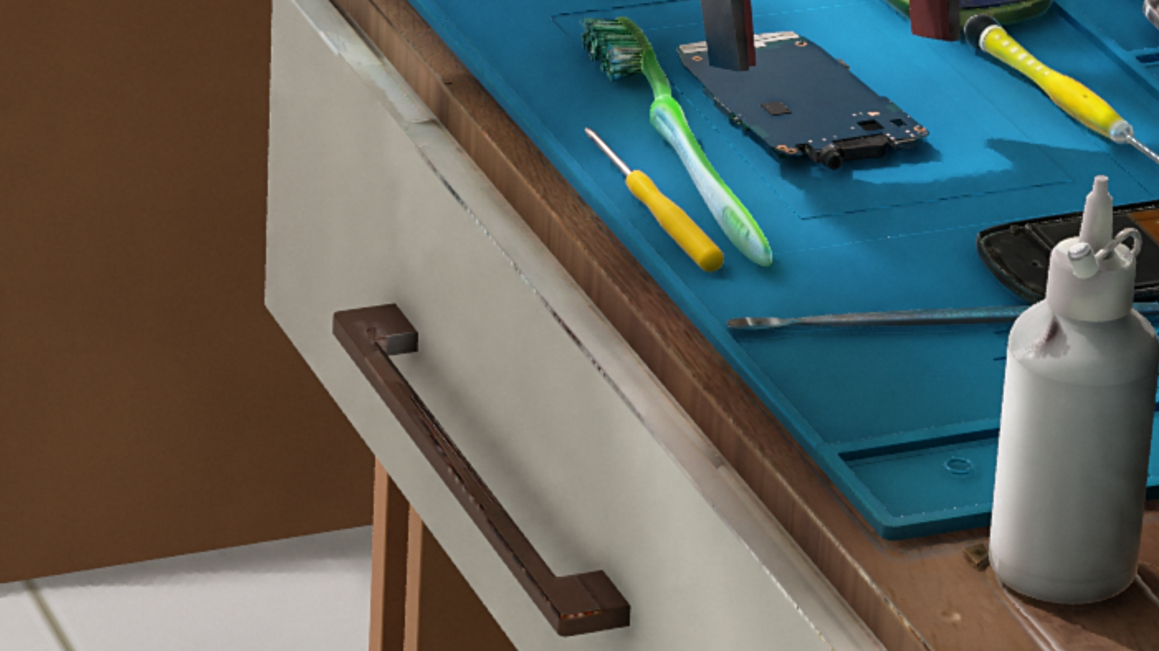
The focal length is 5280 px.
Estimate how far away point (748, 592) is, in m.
1.563
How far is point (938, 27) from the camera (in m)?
1.759
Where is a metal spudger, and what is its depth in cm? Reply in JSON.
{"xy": [1014, 311], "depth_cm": 165.8}
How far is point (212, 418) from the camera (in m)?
3.102
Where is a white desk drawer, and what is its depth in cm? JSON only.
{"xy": [554, 425], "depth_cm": 169.6}
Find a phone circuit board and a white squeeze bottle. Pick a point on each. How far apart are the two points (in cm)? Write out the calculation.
Phone circuit board: pixel (782, 108), depth ~ 177.9 cm
White squeeze bottle: pixel (1096, 458), depth ~ 148.7 cm
Gap across the image ~ 13.6 cm
Depth gap = 177.9 - 148.7 = 29.2 cm
Straight-line distance = sqrt(gap across the image**2 + depth gap**2) = sqrt(13.6**2 + 29.2**2) = 32.2 cm
